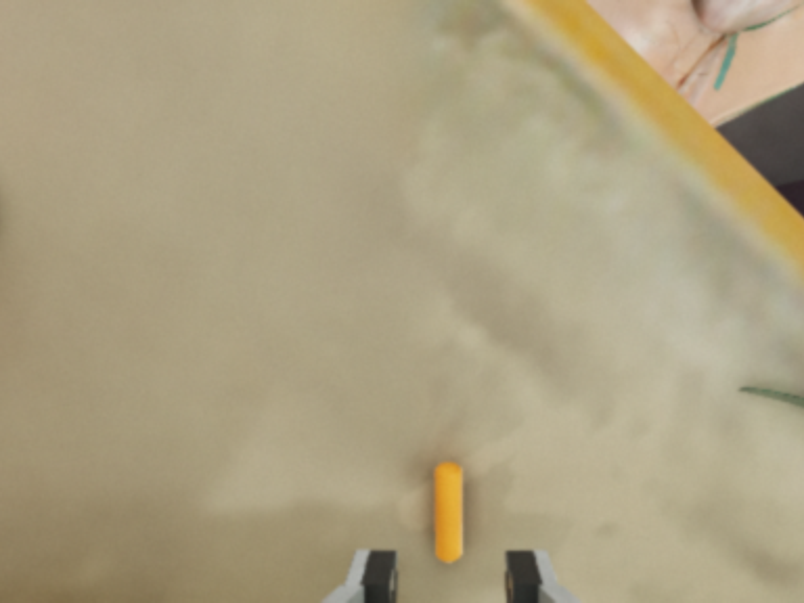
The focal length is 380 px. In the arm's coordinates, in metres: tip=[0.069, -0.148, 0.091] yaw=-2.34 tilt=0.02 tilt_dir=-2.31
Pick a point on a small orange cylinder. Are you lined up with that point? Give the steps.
Small orange cylinder: at (451, 549)
Where the gripper would land: (450, 506)
Error right in the picture: about 0.000 m
Error up in the picture: about -0.022 m
Picture right, in the arm's axes = (cos(yaw), sin(yaw)) = (cos(-2.34), sin(-2.34)) = (-0.696, -0.718)
Picture up, in the arm's axes = (-sin(yaw), cos(yaw)) = (0.718, -0.696)
Move = error right * picture right + error up * picture up = 0.000 * (-0.696, -0.718) + (-0.022) * (0.718, -0.696) = (-0.016, 0.015) m
Goal = tip + move = (0.069, -0.148) + (-0.016, 0.015) = (0.053, -0.133) m
Distance to move = sqrt((-0.016)^2 + 0.015^2) = 0.022 m
Lined up (within 0.02 m)? 0.022 >= 0.02, so no
